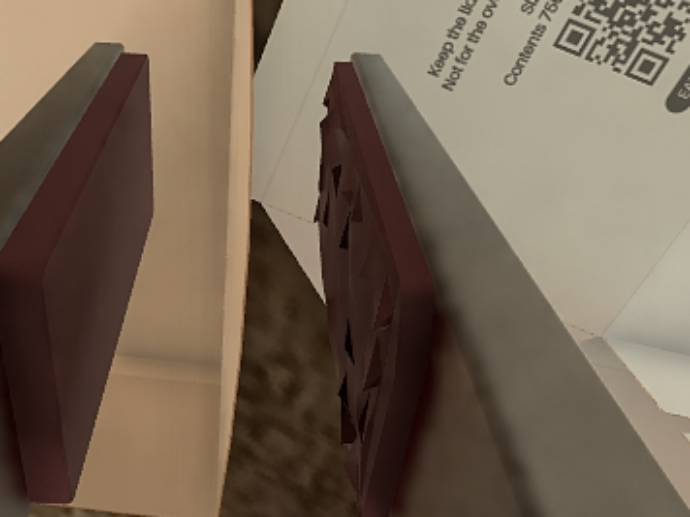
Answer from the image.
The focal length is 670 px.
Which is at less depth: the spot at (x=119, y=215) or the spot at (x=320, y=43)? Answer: spot at (x=119, y=215)
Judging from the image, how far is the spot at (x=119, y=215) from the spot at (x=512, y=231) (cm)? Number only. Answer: 15.4
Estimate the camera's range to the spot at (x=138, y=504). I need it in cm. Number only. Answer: 18.0
